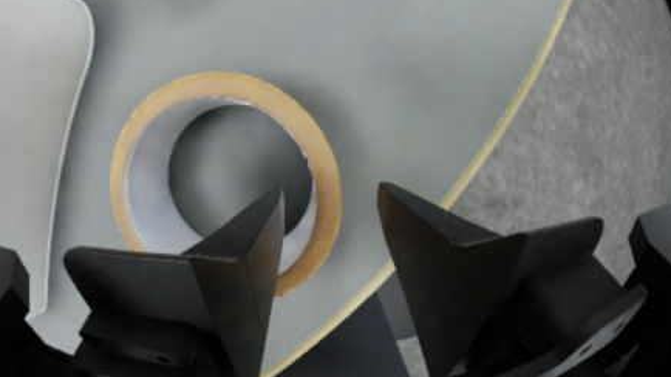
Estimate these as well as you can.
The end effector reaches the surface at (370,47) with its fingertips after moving 2.2cm to the right, 5.6cm up and 4.8cm forward.
